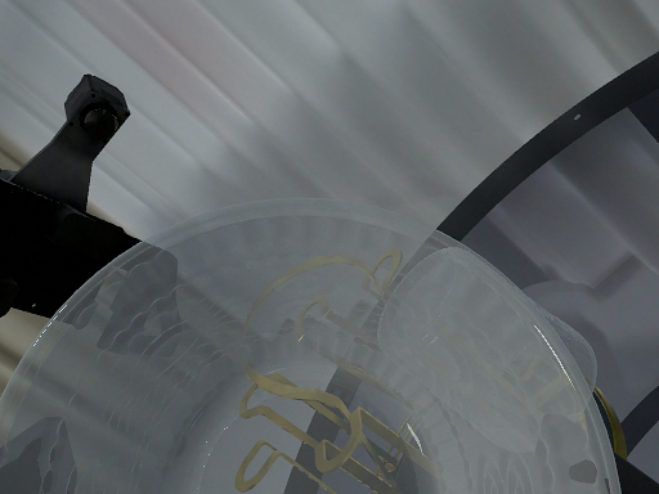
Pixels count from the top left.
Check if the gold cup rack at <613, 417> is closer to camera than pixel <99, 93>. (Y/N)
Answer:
N
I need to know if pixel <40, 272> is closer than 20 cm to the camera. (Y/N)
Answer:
N
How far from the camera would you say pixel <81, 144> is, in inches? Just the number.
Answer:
14
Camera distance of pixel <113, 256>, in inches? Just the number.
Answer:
15
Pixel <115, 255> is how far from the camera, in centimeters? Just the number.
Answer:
37
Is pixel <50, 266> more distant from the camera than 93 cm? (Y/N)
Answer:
N
